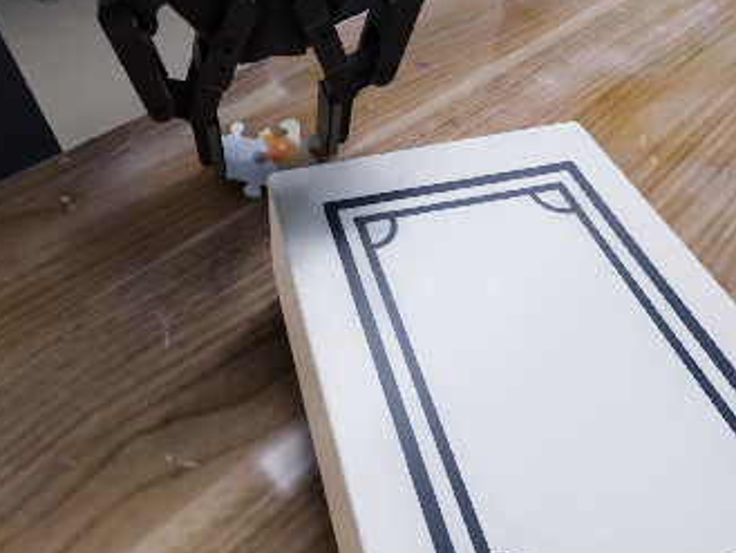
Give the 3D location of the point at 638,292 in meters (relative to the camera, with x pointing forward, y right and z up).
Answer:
(0.154, 0.072, -0.003)

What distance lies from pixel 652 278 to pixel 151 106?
197 mm

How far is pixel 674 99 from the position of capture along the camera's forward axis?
343 millimetres

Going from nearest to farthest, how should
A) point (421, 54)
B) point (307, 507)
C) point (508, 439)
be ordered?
point (508, 439), point (307, 507), point (421, 54)

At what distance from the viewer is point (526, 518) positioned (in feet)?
0.386

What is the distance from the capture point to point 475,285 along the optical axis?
0.486 feet

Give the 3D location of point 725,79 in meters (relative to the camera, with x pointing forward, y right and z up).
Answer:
(0.360, 0.224, 0.132)

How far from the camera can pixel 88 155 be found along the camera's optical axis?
260 millimetres

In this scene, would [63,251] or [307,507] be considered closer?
[307,507]

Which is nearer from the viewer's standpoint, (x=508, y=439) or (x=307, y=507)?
(x=508, y=439)

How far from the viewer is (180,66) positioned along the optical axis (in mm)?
1658

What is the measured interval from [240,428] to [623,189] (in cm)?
16.2

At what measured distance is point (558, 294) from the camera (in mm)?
150

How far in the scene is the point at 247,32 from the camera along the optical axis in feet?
0.586

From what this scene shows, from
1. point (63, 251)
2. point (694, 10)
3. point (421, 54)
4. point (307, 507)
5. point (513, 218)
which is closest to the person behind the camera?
point (513, 218)

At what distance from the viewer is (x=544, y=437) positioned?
0.128 meters

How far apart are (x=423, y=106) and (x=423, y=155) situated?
0.519ft

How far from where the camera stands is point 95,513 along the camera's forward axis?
0.170 m

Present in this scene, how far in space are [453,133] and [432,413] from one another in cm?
21.9

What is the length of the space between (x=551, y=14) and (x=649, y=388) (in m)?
0.345

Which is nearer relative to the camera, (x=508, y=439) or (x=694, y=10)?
(x=508, y=439)

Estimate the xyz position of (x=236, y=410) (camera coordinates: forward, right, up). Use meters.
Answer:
(0.198, -0.058, -0.055)

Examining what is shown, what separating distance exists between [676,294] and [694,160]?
198 mm
